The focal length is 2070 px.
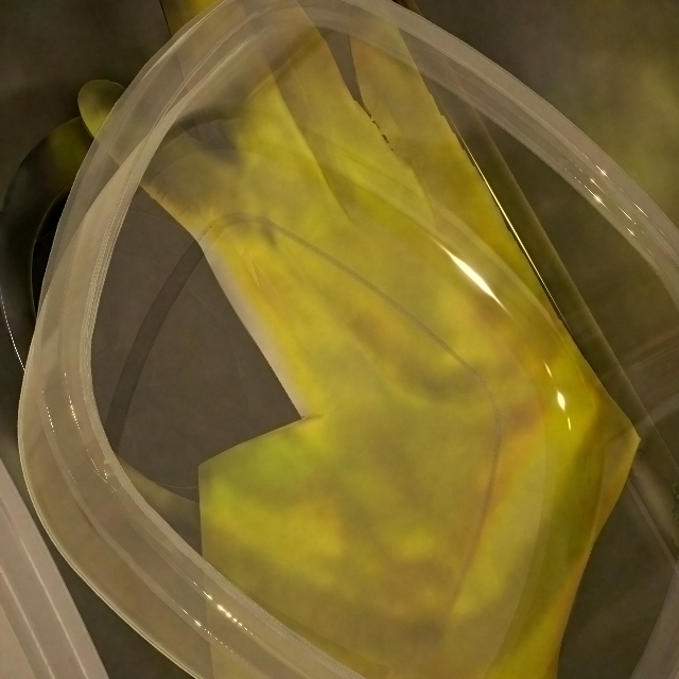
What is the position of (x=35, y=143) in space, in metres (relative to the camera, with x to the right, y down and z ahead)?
(-0.071, -0.046, 0.484)

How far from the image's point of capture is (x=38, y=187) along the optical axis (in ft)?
1.576

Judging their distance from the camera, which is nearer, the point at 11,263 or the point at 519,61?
the point at 11,263

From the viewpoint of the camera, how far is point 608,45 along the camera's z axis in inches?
21.28

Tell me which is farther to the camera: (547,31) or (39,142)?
(547,31)

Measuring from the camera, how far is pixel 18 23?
49.6 cm

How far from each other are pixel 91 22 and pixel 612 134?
14.0cm

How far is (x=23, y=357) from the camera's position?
0.455 m

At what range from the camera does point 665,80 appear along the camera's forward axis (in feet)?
1.750

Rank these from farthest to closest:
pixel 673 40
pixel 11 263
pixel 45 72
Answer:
pixel 673 40
pixel 45 72
pixel 11 263

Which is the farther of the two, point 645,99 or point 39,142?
point 645,99

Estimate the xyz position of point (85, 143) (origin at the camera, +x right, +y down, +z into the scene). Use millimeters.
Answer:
(-61, -47, 496)

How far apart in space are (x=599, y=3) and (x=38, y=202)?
0.524 feet

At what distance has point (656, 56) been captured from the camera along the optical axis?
0.533 meters

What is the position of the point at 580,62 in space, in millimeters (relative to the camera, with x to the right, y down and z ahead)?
(64, -73, 547)

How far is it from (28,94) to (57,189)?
0.024 metres

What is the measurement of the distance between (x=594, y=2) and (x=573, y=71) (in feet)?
0.064

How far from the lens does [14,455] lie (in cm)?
44.2

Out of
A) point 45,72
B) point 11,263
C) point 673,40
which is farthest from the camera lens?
point 673,40

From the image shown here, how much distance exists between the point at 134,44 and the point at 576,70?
0.118m

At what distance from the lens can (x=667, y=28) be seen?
0.529 m

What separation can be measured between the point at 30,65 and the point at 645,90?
159 millimetres

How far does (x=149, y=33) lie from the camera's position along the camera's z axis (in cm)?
52.4
